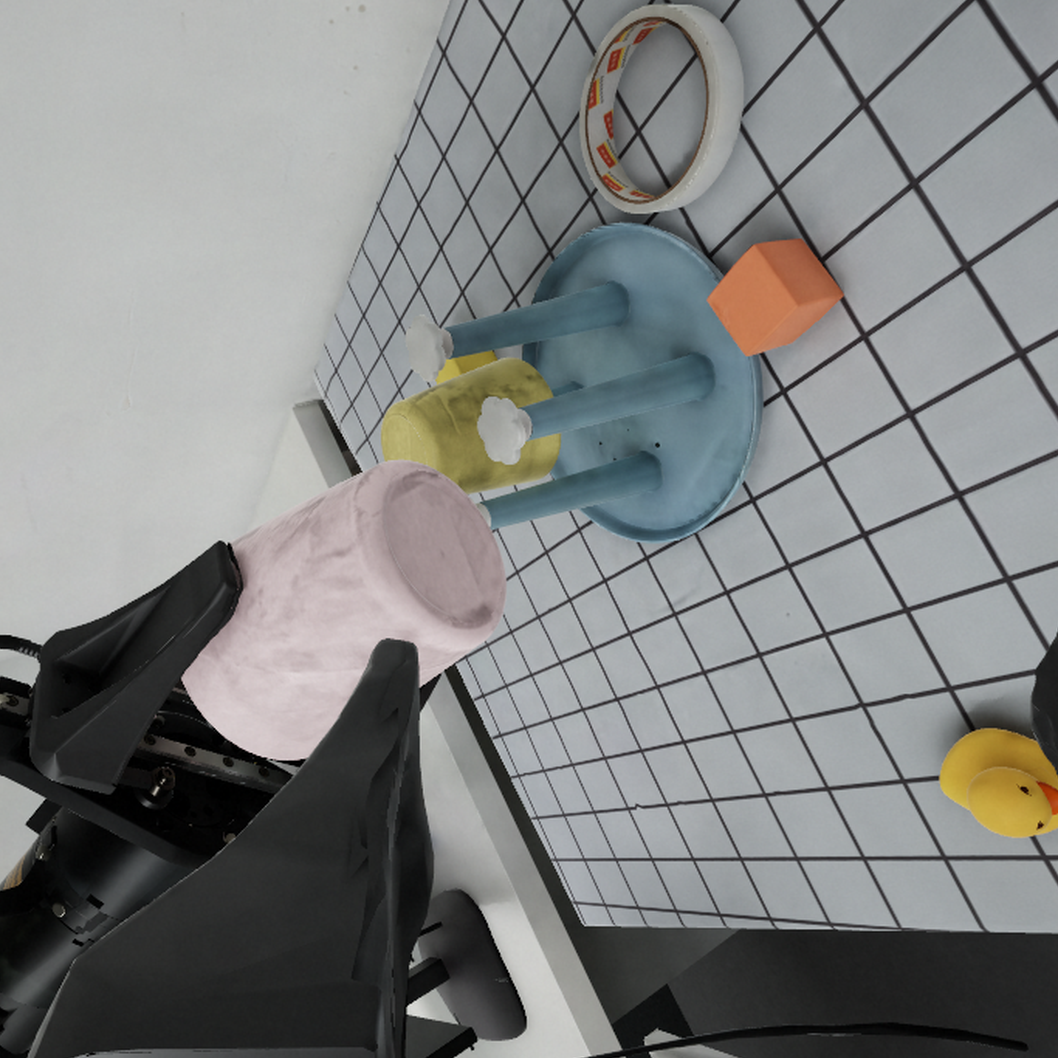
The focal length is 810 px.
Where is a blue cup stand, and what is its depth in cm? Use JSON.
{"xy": [615, 401], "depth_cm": 39.6}
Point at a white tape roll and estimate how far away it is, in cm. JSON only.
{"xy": [620, 50], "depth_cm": 40.6}
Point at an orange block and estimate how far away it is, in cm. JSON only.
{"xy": [747, 302], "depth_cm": 35.9}
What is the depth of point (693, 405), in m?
0.441
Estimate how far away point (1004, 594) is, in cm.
33.6
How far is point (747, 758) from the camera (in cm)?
48.9
